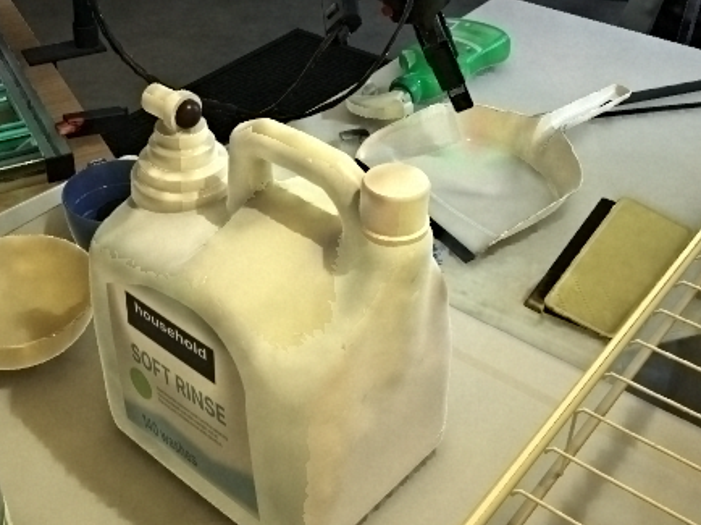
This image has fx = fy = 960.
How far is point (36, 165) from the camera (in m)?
1.31
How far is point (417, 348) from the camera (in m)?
0.57
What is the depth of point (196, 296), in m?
0.56
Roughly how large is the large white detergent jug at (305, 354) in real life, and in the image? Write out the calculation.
Physical span ~ 26.7 cm
Edges: (126, 198), (424, 457)
Span in pixels = sqrt((424 - 126)**2 + (457 - 198)**2) = 395 px
